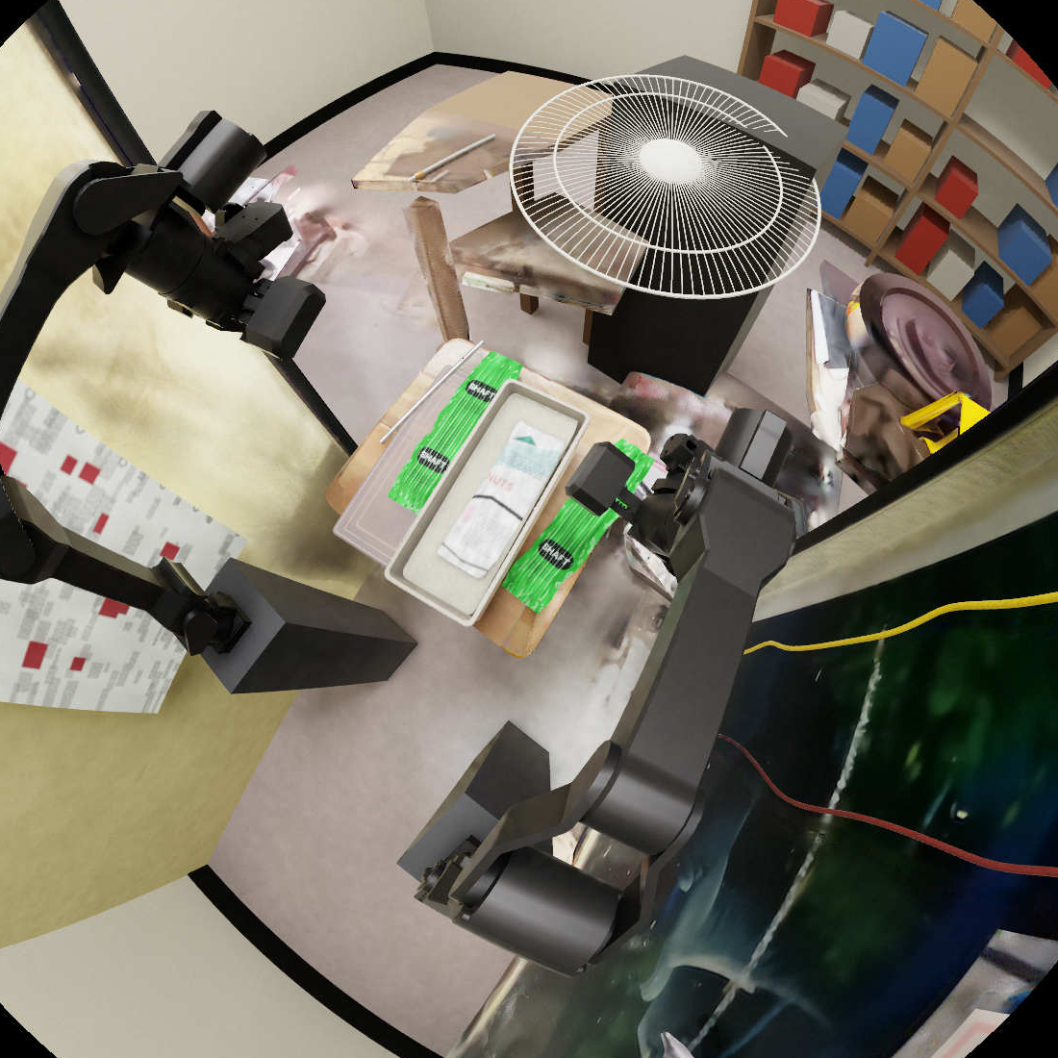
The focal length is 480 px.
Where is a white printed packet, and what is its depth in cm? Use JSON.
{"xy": [496, 501], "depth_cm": 53.2}
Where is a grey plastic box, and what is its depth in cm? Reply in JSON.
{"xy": [465, 451], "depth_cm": 54.0}
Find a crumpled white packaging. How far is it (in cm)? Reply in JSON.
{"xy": [827, 325], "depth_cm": 45.8}
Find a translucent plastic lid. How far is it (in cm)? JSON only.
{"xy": [371, 525], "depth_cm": 59.2}
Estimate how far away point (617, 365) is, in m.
1.37
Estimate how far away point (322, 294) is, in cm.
32.5
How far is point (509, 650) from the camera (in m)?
0.56
